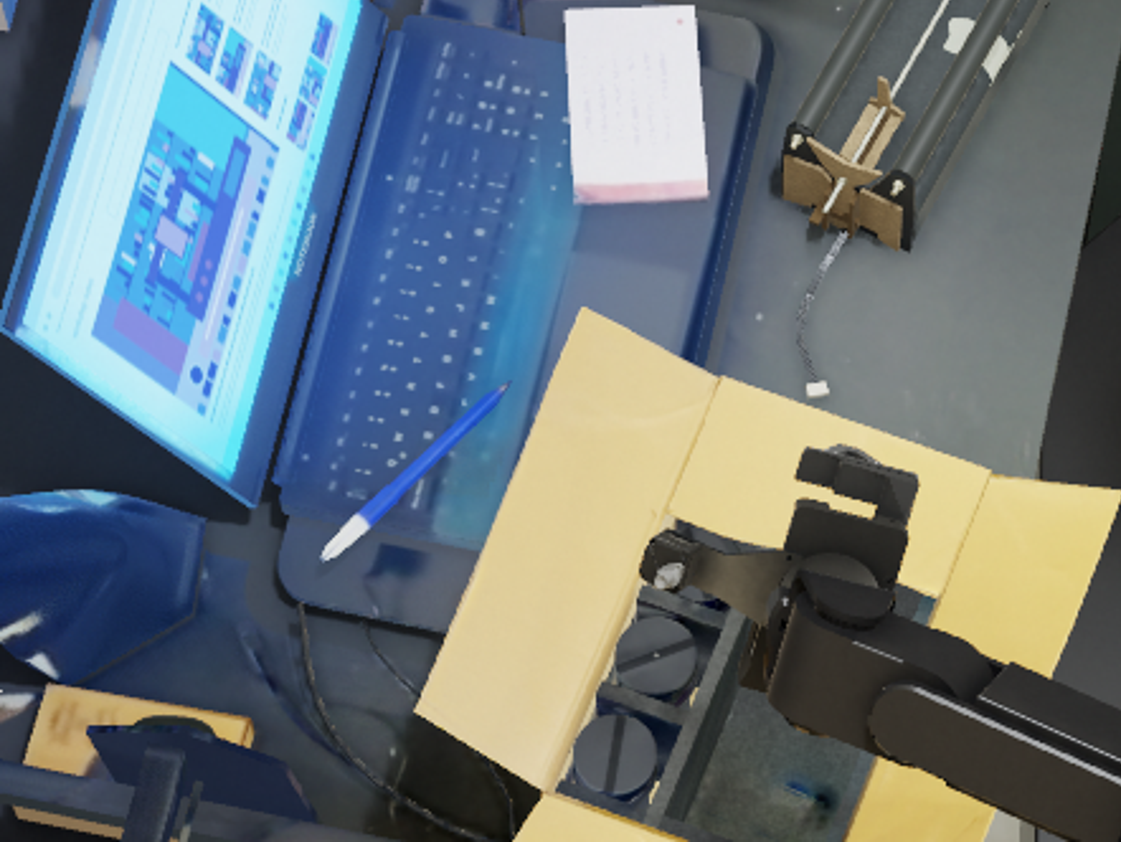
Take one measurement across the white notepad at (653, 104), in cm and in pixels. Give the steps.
Actual size ≈ 8.4 cm
Edges: (570, 109), (701, 102)
Apparent size = √((701 - 570)² + (109 - 102)²) = 131 px
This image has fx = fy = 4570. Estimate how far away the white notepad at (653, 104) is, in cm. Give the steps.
Distance = focal length × actual size / apparent size = 4570 × 8.4 / 131 = 293.0 cm
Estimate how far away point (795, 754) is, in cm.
276.6
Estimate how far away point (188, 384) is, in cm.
276.8
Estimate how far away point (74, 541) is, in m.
2.761
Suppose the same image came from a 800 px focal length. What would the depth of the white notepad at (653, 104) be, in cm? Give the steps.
Distance = focal length × actual size / apparent size = 800 × 8.4 / 131 = 51.3 cm
